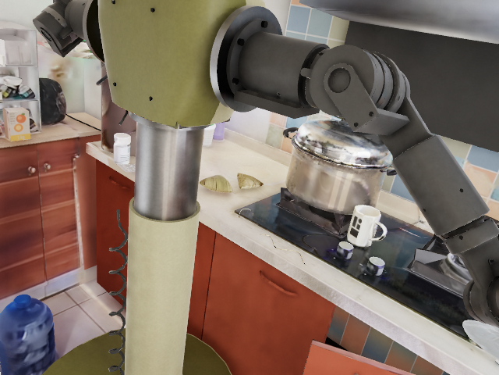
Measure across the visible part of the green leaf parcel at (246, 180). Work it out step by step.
Physical size ~ 7.9 cm
Edge pixels: (237, 180), (259, 180)
Size in pixels = 259 - 237 = 22 px
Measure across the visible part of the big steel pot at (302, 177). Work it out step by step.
Physical size ~ 28.3 cm
Edge pixels: (287, 170), (379, 193)
Size in pixels = sqrt((379 - 287)**2 + (193 - 170)**2) = 95 px
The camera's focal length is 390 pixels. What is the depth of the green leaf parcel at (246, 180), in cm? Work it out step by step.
Depth = focal length * physical size / size in pixels = 390 * 7.9 / 22 = 140.0 cm
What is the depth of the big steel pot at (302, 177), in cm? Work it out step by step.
Depth = focal length * physical size / size in pixels = 390 * 28.3 / 95 = 116.2 cm
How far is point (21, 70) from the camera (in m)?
1.56
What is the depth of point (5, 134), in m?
1.47
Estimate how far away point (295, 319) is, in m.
1.09
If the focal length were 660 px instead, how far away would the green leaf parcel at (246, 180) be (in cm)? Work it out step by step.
Depth = focal length * physical size / size in pixels = 660 * 7.9 / 22 = 237.0 cm
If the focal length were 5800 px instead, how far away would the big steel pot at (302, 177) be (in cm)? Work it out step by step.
Depth = focal length * physical size / size in pixels = 5800 * 28.3 / 95 = 1727.8 cm
